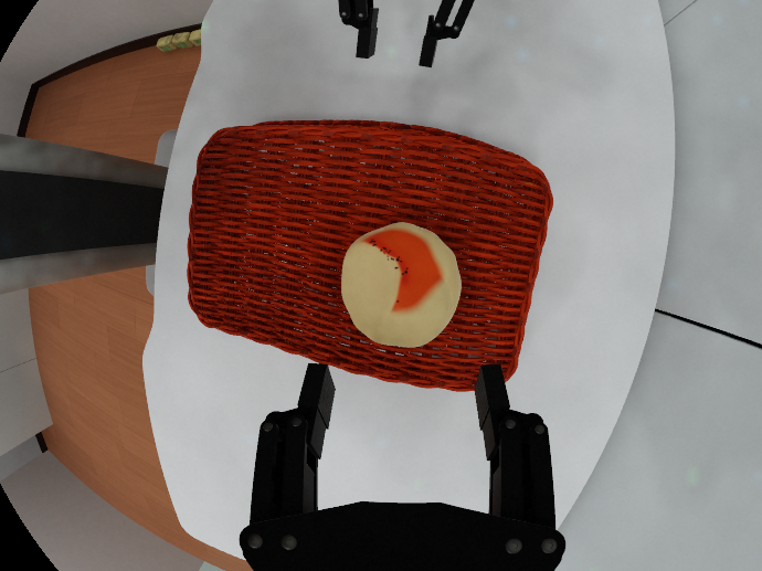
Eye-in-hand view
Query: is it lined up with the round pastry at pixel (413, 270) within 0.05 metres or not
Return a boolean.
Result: true
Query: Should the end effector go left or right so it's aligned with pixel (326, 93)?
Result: Left.
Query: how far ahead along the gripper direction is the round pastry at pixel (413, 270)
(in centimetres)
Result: Approximately 3.3 centimetres.
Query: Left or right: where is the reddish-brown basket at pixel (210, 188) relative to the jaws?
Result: I'd say left.
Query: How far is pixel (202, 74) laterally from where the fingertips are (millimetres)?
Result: Something like 228 millimetres to the left.
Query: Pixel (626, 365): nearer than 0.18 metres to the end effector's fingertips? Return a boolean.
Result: false
